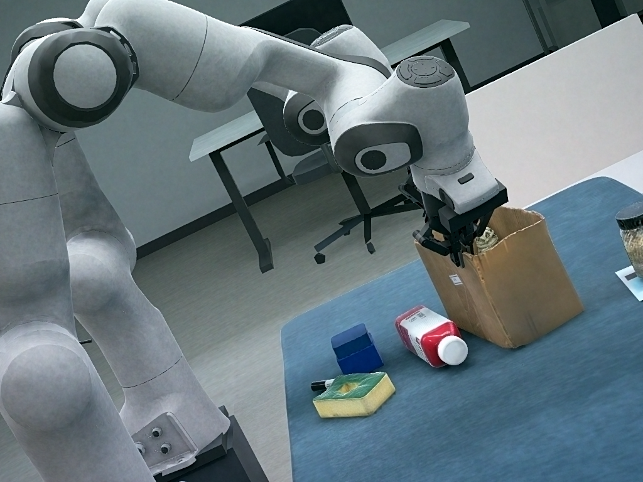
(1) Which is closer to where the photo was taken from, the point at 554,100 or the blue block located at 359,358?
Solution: The blue block located at 359,358
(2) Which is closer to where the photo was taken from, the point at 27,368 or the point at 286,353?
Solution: The point at 27,368
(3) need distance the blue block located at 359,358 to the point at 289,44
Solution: ~1.9 ft
